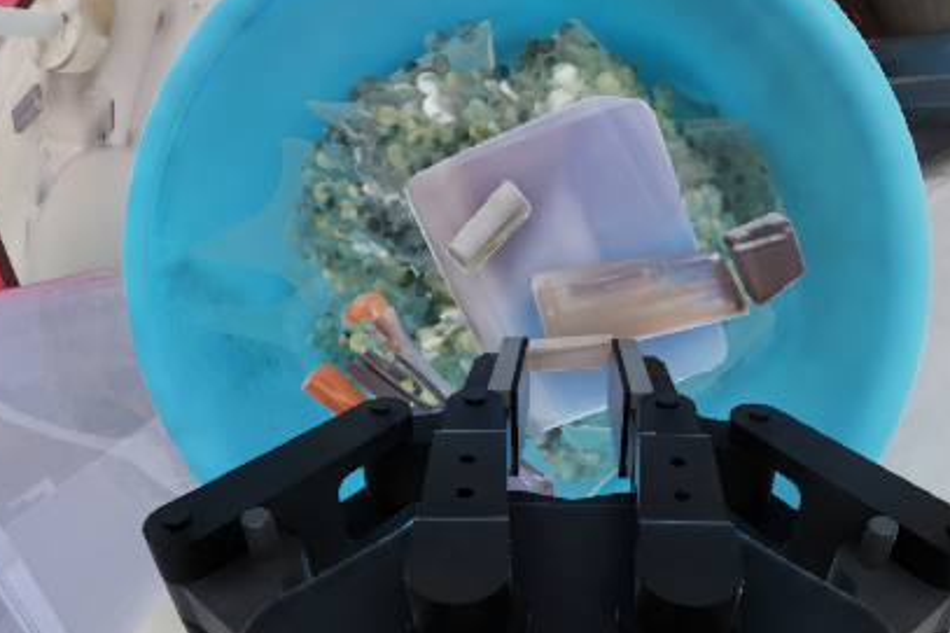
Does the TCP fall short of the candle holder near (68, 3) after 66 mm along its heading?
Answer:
yes
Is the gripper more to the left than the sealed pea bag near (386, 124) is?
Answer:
no
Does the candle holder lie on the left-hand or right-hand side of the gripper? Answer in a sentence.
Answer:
From the hand's current position, the candle holder is to the left.
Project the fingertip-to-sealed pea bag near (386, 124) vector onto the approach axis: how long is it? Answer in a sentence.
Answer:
The approach-axis offset between the TCP and the sealed pea bag near (386, 124) is 48 mm.
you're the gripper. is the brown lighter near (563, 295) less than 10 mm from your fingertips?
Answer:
no
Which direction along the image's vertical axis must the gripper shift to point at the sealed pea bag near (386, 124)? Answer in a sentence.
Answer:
For pointing at the sealed pea bag near (386, 124), the required shift in the wrist image is up.
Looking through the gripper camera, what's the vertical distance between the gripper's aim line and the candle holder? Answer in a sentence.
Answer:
The gripper-frame vertical offset from the gripper line to the candle holder comes out to 153 mm up.
